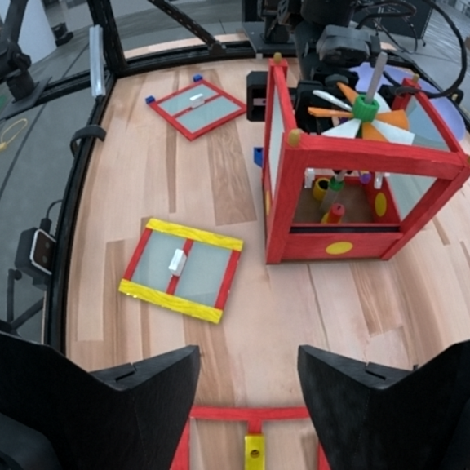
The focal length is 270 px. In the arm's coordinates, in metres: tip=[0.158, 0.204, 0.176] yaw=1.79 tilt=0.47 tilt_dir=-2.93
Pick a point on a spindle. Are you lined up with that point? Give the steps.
Spindle: pixel (374, 83)
Going straight down, the gripper lands at: (246, 365)
Offset right in the picture: about 0.087 m
Offset up in the picture: about 0.161 m
Picture right, in the arm's axes = (cos(yaw), sin(yaw)) = (cos(1.79), sin(1.79)) = (-0.217, 0.976)
Picture up, in the arm's axes = (-sin(yaw), cos(yaw)) = (-0.976, -0.217)
Move = offset right * picture right + offset up * picture up = 0.087 * (-0.217, 0.976) + 0.161 * (-0.976, -0.217) = (-0.176, 0.050) m
Goal = tip + move = (0.158, 0.204) + (-0.176, 0.050) = (-0.018, 0.254) m
Length of the move = sqrt((-0.176)^2 + 0.050^2) = 0.183 m
Lined up (within 0.02 m)? 0.183 >= 0.02, so no
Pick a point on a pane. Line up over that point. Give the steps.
Pane: pixel (193, 280)
Going straight down, the gripper lands at: (246, 365)
Offset right in the picture: about -0.052 m
Offset up in the picture: about 0.082 m
Picture right, in the arm's axes = (cos(yaw), sin(yaw)) = (cos(1.79), sin(1.79)) = (-0.217, 0.976)
Picture up, in the arm's axes = (-sin(yaw), cos(yaw)) = (-0.976, -0.217)
Move = offset right * picture right + offset up * picture up = -0.052 * (-0.217, 0.976) + 0.082 * (-0.976, -0.217) = (-0.069, -0.069) m
Goal = tip + move = (0.158, 0.204) + (-0.069, -0.069) = (0.089, 0.135) m
Length of the move = sqrt((-0.069)^2 + (-0.069)^2) = 0.098 m
Lined up before the move (within 0.02 m)? 0.098 >= 0.02, so no
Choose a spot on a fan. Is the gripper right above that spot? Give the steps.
Fan: pixel (360, 119)
Going straight down, the gripper lands at: (246, 365)
Offset right in the picture: about 0.083 m
Offset up in the picture: about 0.156 m
Picture right, in the arm's axes = (cos(yaw), sin(yaw)) = (cos(1.79), sin(1.79)) = (-0.217, 0.976)
Picture up, in the arm's axes = (-sin(yaw), cos(yaw)) = (-0.976, -0.217)
Move = offset right * picture right + offset up * picture up = 0.083 * (-0.217, 0.976) + 0.156 * (-0.976, -0.217) = (-0.170, 0.047) m
Goal = tip + move = (0.158, 0.204) + (-0.170, 0.047) = (-0.012, 0.251) m
Length of the move = sqrt((-0.170)^2 + 0.047^2) = 0.176 m
Lined up (within 0.02 m)? 0.176 >= 0.02, so no
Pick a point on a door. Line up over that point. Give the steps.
Door: pixel (218, 108)
Going straight down, the gripper lands at: (246, 365)
Offset right in the picture: about -0.046 m
Offset up in the picture: about 0.364 m
Picture right, in the arm's axes = (cos(yaw), sin(yaw)) = (cos(1.79), sin(1.79)) = (-0.217, 0.976)
Picture up, in the arm's axes = (-sin(yaw), cos(yaw)) = (-0.976, -0.217)
Move = offset right * picture right + offset up * picture up = -0.046 * (-0.217, 0.976) + 0.364 * (-0.976, -0.217) = (-0.345, -0.124) m
Goal = tip + move = (0.158, 0.204) + (-0.345, -0.124) = (-0.187, 0.080) m
Length of the move = sqrt((-0.345)^2 + (-0.124)^2) = 0.367 m
Lined up before the move (within 0.02 m)? 0.367 >= 0.02, so no
